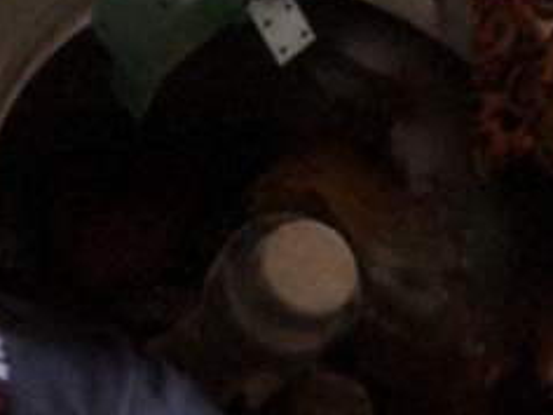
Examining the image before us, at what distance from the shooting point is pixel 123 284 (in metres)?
1.149

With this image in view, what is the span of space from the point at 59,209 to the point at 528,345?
442mm

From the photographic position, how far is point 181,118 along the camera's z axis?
1.231m

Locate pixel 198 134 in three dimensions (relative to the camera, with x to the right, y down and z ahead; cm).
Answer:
(-7.9, -7.3, 124.5)

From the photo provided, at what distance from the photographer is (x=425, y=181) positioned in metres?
1.154

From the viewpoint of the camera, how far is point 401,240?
123.6 cm

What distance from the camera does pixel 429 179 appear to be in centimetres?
114.6

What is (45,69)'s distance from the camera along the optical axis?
1.030 m

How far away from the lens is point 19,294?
43.51 inches

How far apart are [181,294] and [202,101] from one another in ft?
0.613

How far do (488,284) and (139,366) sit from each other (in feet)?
2.090

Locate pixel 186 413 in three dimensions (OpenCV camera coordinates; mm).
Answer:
(-38, 86, 512)

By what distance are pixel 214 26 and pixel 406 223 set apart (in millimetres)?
629

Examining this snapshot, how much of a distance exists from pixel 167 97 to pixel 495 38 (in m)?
0.469

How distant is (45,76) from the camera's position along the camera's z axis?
1.046 meters

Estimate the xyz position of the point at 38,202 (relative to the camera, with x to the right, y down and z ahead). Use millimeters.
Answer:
(-227, -5, 1179)

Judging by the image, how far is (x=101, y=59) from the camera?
3.532 ft
